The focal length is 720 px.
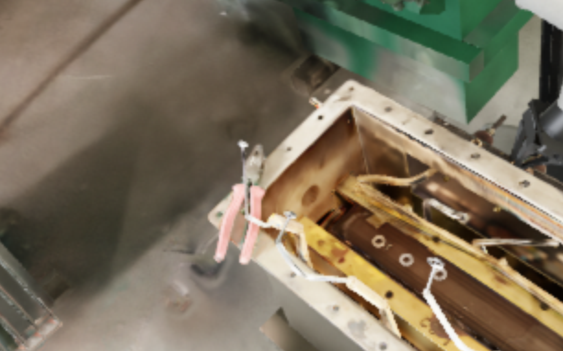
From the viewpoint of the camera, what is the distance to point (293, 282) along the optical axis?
1.098 m

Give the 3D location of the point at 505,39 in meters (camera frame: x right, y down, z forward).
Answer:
(0.631, -0.382, 1.970)

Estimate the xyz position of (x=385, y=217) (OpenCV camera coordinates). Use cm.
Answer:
(18.7, 7.5, 128.7)

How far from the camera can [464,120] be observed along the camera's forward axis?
86.31 inches

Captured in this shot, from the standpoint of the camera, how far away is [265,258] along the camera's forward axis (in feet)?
3.726

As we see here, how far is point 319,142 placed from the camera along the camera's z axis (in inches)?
49.60

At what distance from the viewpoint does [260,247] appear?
1150mm

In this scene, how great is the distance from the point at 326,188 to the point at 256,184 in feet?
0.615

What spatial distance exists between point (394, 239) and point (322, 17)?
1.159 m

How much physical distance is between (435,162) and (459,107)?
1.037m

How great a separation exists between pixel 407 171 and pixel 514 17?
35.50 inches

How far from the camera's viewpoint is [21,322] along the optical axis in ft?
6.830

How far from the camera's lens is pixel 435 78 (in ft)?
7.050

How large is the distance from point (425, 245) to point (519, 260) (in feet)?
0.514

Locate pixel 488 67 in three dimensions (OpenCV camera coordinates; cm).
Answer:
(63.0, -32.9, 213.4)

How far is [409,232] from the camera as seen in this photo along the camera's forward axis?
1.256 m

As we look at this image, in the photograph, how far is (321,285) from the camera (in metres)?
1.081
